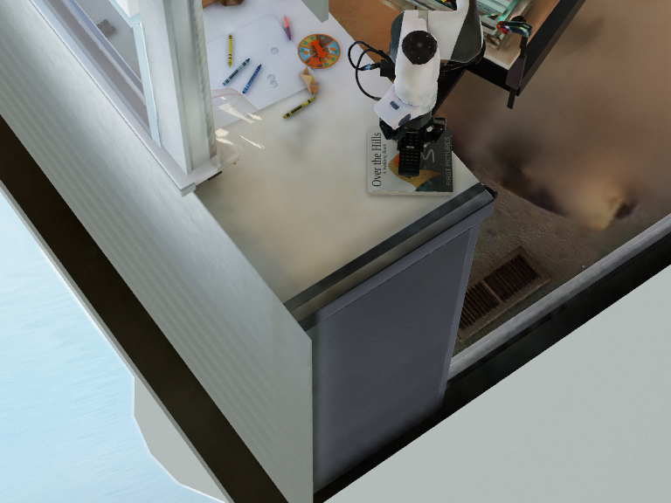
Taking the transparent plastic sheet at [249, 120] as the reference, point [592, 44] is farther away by 1.51 m.
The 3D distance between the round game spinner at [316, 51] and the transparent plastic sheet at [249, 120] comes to 0.26 m.
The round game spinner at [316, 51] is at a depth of 3.39 m.
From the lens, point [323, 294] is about 3.09 m away.
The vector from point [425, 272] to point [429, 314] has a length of 0.25 m.
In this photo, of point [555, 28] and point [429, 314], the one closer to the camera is point [429, 314].
